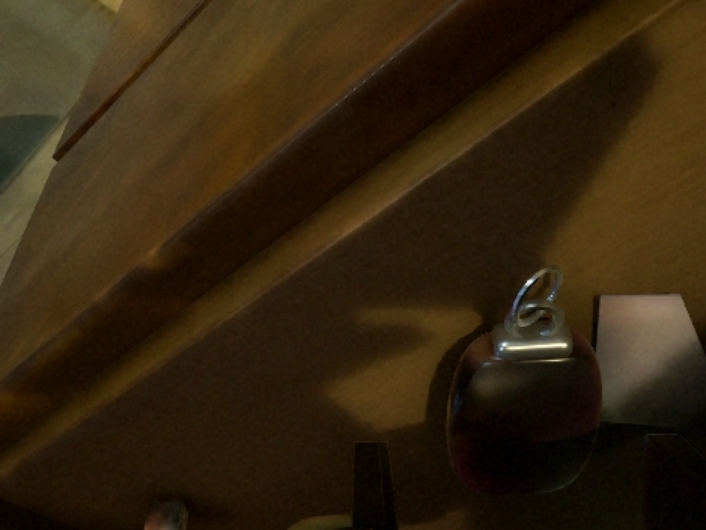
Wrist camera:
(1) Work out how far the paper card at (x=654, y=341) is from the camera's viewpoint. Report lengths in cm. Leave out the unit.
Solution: 16.3
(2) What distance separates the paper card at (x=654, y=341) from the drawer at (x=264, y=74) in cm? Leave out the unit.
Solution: 10.1
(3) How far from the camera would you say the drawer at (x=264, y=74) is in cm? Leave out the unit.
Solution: 17.4
